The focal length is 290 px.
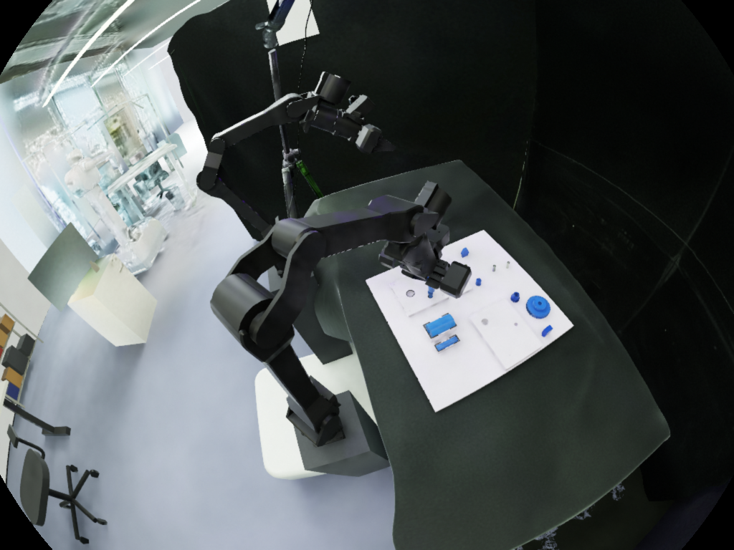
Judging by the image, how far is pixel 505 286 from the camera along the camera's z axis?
66.2cm

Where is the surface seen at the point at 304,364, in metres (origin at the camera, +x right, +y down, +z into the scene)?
(-0.276, 0.396, 1.206)

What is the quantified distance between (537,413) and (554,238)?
99.6 centimetres

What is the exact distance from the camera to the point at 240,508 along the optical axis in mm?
958

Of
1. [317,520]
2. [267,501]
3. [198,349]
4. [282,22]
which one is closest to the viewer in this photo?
[282,22]

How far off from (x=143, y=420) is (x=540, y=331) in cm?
216.4

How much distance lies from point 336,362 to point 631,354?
131.9cm

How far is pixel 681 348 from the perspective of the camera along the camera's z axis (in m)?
0.55

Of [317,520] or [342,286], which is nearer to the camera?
[342,286]

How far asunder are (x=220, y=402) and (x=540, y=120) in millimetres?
2096

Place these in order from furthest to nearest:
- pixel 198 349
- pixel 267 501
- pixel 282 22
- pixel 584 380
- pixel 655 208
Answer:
pixel 198 349 → pixel 267 501 → pixel 655 208 → pixel 282 22 → pixel 584 380

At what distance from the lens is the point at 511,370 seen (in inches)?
20.87

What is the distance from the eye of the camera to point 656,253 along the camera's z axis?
2.087 ft

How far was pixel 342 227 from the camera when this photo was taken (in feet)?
0.98

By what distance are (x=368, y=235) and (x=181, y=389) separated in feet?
5.81

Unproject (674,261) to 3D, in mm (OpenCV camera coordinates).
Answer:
(1038, -47, 569)

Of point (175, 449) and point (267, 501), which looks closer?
point (267, 501)

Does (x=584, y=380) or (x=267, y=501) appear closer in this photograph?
(x=584, y=380)

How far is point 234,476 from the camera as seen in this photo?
1.07 metres

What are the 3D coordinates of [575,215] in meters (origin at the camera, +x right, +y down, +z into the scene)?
(0.879, -0.249, 0.972)

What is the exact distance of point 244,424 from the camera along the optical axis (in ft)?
4.14

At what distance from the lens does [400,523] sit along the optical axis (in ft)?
1.26

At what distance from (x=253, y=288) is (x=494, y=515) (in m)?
0.54
